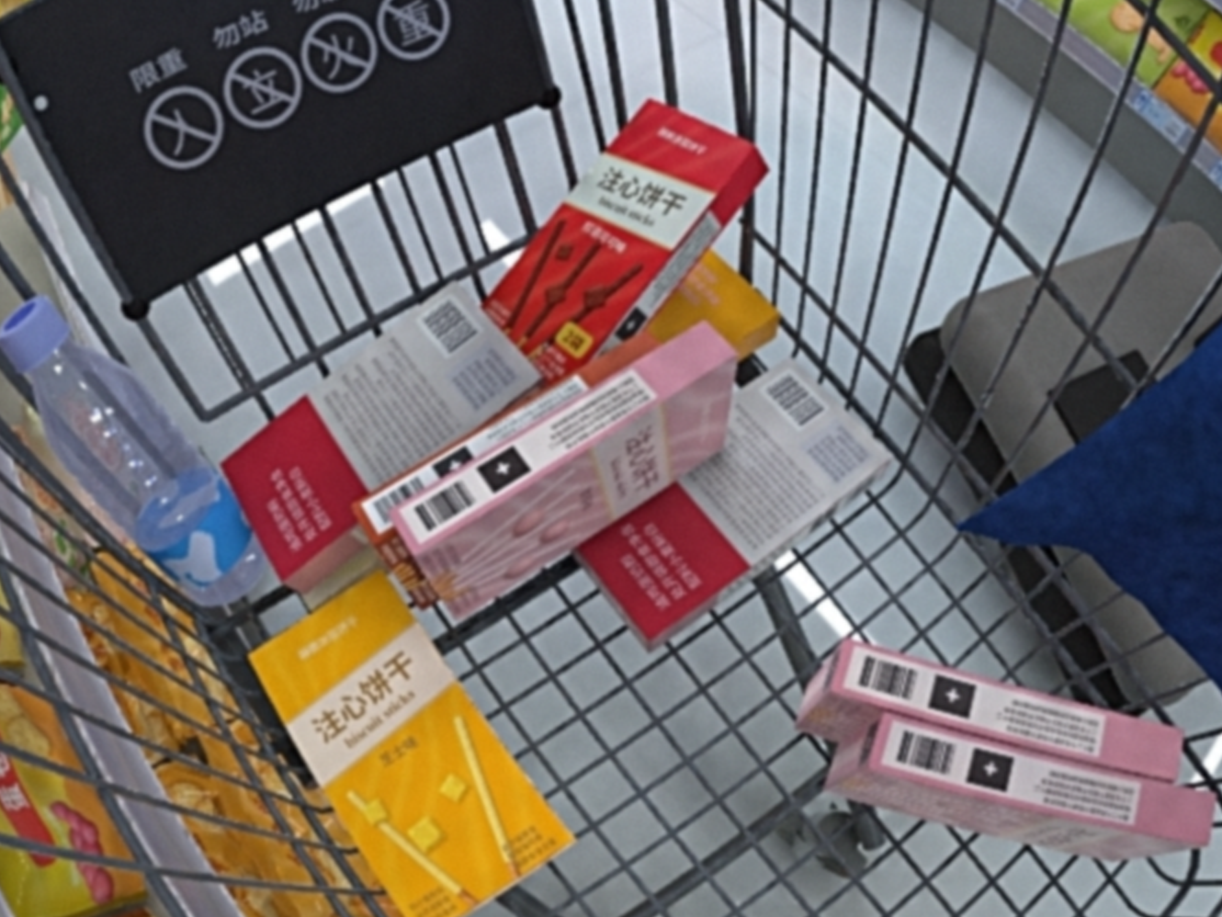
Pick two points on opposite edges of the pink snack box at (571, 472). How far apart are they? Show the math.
Real size ~ 15.4 cm
Endpoints: (420, 567), (734, 371)
Size in the image = sqrt((734 - 420)**2 + (567 - 371)**2) = 370 px
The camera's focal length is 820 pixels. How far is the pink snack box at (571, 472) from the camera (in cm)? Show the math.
Depth = focal length * real size / size in the image = 820 * 15.4 / 370 = 34.1 cm
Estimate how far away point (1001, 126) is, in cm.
120.0
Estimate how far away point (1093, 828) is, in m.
0.245
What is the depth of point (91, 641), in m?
0.535
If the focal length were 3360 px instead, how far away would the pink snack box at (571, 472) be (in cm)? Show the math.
Depth = focal length * real size / size in the image = 3360 * 15.4 / 370 = 139.8 cm
